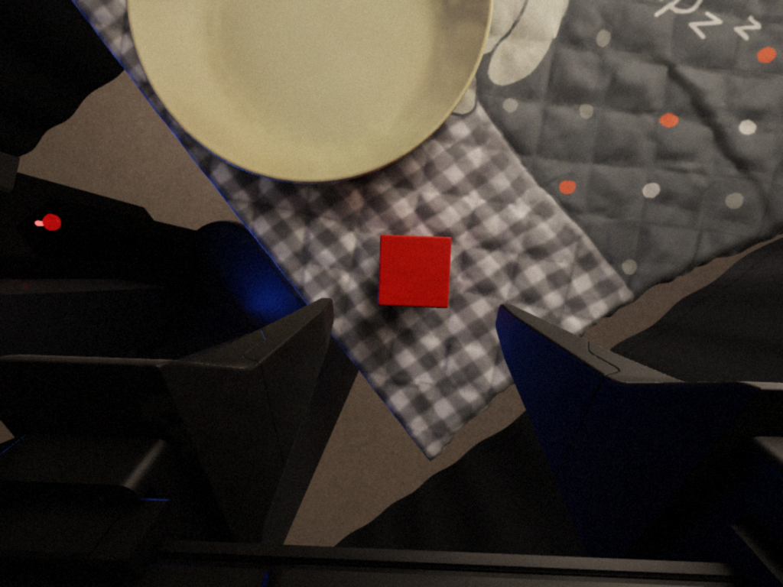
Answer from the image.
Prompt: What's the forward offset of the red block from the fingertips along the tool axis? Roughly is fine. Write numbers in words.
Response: Two centimetres

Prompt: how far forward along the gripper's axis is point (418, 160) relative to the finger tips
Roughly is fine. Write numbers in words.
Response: Ten centimetres

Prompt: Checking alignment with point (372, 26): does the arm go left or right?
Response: Left

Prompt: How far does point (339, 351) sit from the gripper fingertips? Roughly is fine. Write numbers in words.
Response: Thirty-one centimetres

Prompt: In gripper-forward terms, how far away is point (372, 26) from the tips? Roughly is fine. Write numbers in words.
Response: Thirteen centimetres

